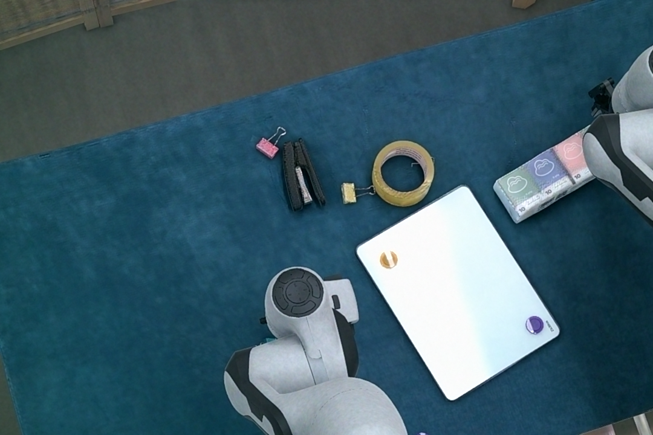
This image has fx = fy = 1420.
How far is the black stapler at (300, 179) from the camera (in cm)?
241.8
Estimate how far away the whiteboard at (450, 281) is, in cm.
234.1
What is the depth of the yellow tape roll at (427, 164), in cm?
233.8
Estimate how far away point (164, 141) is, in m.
2.361
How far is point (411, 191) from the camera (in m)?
2.324
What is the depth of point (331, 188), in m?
2.366
